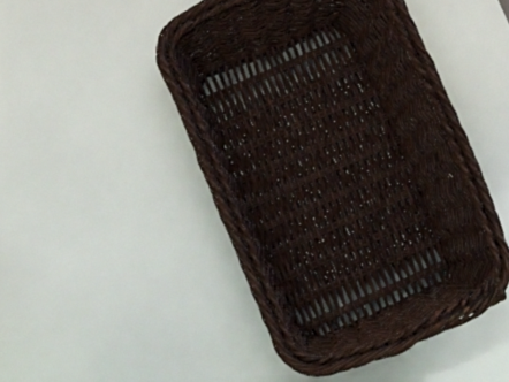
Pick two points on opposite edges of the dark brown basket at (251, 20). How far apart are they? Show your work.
Real size ≈ 19.6 cm
Opposite edges: (217, 209), (455, 111)
Size in pixels = √((455 − 217)² + (209 − 111)²) = 257 px
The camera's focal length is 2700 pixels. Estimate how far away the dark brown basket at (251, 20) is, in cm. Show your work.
Distance = focal length × real size / size in pixels = 2700 × 19.6 / 257 = 205.9 cm
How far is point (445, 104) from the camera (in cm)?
205.6
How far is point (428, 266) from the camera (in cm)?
211.7
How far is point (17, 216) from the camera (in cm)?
211.7
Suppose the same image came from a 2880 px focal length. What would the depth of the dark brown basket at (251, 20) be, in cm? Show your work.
Distance = focal length × real size / size in pixels = 2880 × 19.6 / 257 = 219.6 cm
